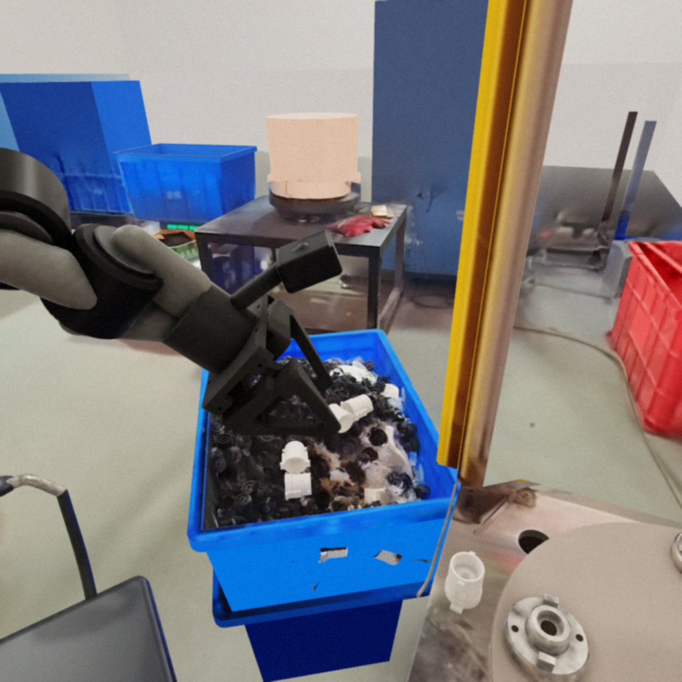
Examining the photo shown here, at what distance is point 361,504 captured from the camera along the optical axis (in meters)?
0.817

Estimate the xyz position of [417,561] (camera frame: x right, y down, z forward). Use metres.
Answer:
(0.127, 0.368, 0.788)

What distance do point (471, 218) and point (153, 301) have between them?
0.311 metres

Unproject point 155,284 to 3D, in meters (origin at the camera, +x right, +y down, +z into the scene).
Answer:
(-0.114, -0.035, 0.291)

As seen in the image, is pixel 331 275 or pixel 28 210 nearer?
pixel 28 210

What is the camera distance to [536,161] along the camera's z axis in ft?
1.392

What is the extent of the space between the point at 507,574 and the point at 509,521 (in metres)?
0.076

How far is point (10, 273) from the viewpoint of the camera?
245 mm

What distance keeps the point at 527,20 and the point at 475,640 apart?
558mm

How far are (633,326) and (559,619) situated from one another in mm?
1928

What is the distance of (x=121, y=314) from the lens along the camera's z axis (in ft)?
0.941

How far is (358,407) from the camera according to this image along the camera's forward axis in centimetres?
84.3

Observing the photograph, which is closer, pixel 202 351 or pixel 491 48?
pixel 202 351

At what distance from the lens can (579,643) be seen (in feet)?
1.081

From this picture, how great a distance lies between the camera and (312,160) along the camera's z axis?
194.8 cm

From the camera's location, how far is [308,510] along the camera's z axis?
797mm

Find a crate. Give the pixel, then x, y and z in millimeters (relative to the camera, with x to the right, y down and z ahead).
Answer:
(339, 631), at (-3, 569, 925)

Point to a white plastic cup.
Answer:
[463,564]

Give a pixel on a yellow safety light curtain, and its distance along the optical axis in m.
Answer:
(503, 114), 0.417 m

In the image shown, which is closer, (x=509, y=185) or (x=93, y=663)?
(x=509, y=185)
